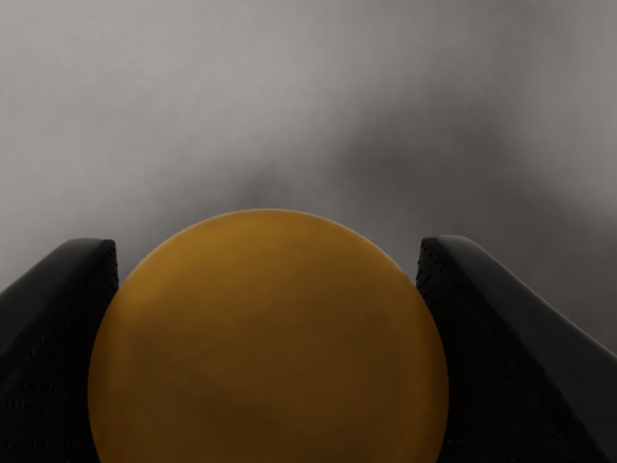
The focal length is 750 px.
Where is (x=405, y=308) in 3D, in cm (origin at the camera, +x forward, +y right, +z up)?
(8.0, 1.0, -0.8)

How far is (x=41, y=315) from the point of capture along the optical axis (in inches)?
2.81

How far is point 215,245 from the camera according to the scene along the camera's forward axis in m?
0.080

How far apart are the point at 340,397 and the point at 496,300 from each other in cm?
1.8

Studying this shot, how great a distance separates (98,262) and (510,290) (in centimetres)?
4.5

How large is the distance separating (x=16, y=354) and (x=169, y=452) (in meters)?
0.018

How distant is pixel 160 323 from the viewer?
3.01 inches

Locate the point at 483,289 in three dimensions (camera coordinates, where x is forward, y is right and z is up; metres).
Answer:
(0.077, 0.018, -0.006)

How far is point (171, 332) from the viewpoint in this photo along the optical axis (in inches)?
3.00

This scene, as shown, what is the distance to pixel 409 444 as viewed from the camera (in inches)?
2.97

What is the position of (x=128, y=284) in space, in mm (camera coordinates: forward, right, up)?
(79, -19, -6)

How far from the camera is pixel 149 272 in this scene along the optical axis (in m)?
0.079

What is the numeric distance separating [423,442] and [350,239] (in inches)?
0.87

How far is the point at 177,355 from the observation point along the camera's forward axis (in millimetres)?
75

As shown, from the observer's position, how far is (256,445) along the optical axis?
73 millimetres

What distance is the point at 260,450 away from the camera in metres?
0.073

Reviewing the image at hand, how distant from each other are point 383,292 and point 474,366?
0.039ft
